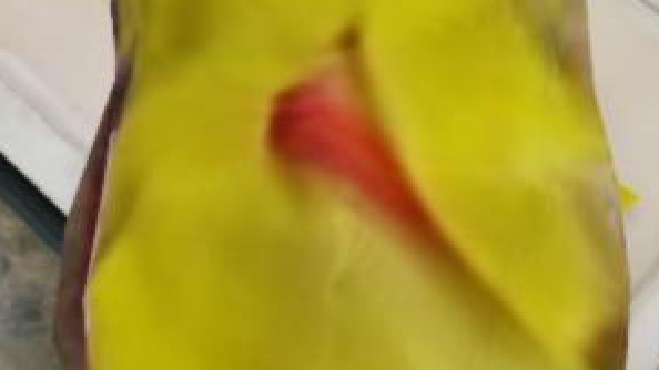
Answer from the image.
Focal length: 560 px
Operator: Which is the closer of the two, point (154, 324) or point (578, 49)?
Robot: Point (154, 324).
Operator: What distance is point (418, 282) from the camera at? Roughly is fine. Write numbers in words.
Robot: Eight centimetres.
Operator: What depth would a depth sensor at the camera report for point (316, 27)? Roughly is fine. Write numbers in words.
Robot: Eleven centimetres.
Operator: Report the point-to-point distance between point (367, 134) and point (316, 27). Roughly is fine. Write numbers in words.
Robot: Three centimetres.
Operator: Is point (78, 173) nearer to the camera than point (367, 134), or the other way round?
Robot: Point (367, 134).
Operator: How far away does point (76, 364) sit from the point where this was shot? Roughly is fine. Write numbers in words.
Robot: Eleven centimetres.
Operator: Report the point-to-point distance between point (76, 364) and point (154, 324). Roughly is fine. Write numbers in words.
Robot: Three centimetres.
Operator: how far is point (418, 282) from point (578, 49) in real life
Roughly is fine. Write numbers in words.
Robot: Six centimetres.
